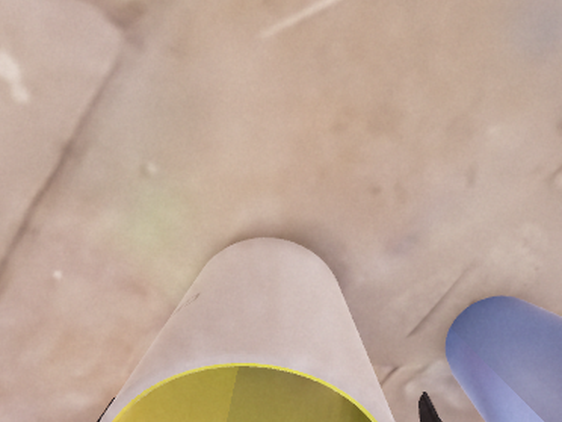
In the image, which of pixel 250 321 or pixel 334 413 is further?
pixel 334 413

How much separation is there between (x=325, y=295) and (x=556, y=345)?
0.094 m

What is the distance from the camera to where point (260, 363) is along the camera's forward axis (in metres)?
0.065

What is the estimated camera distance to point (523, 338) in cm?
12.6

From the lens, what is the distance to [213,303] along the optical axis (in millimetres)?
91

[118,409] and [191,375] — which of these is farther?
[191,375]

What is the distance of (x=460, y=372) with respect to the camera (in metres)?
0.148

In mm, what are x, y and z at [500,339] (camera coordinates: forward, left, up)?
(133, -98, -64)

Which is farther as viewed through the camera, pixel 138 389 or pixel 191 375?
pixel 191 375

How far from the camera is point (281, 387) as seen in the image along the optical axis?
152 mm

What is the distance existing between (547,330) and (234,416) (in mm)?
141

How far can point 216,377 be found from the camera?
0.148 m

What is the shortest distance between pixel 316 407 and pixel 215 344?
92 millimetres

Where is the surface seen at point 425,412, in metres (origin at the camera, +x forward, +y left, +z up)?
(0.086, -0.043, -0.064)

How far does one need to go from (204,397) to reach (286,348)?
0.307ft

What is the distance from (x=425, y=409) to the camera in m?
0.086

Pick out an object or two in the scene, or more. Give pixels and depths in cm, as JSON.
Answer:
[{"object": "white mug", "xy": [275, 406], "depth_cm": 14.2}]

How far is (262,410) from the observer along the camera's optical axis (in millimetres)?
139
